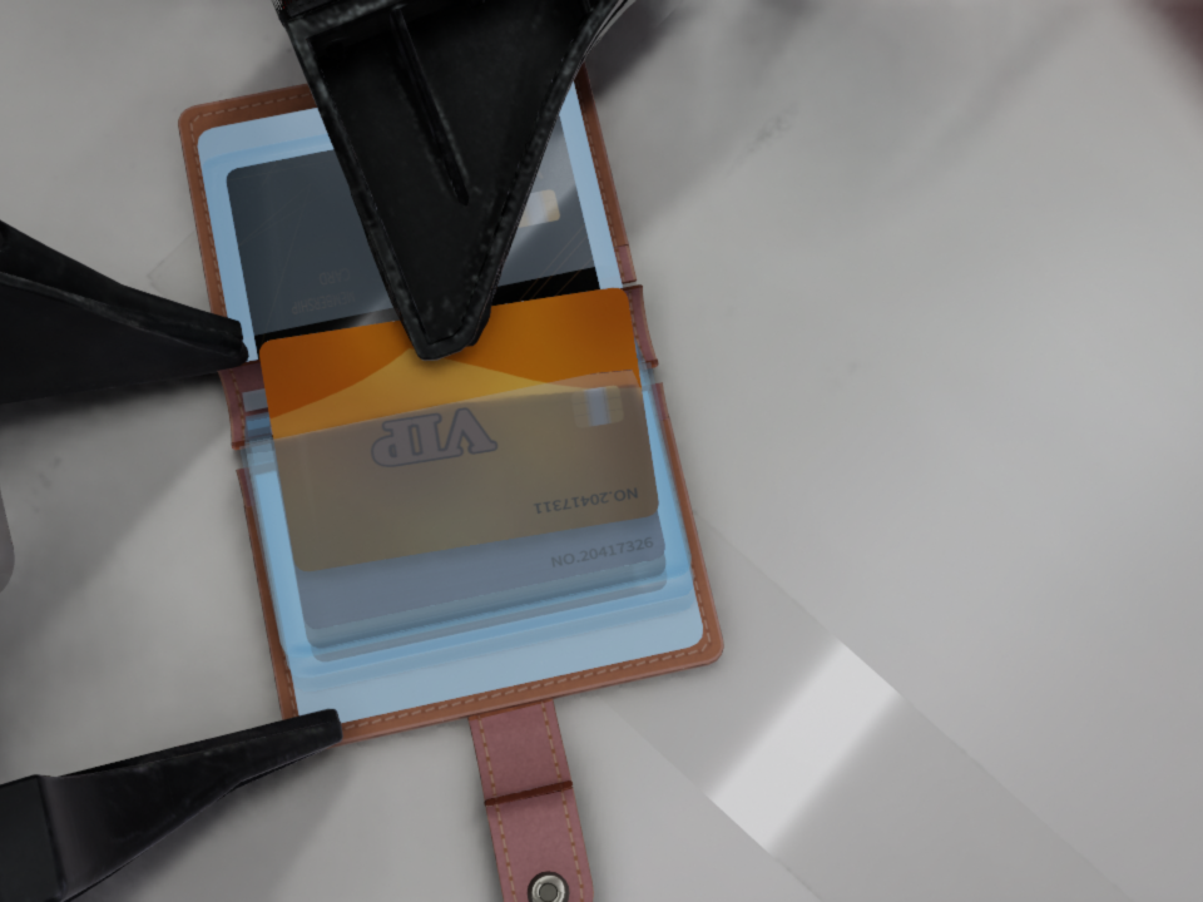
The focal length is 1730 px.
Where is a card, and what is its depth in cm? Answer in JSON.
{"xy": [544, 331], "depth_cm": 39.9}
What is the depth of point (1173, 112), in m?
0.448
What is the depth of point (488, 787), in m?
0.397
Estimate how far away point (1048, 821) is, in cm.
40.5
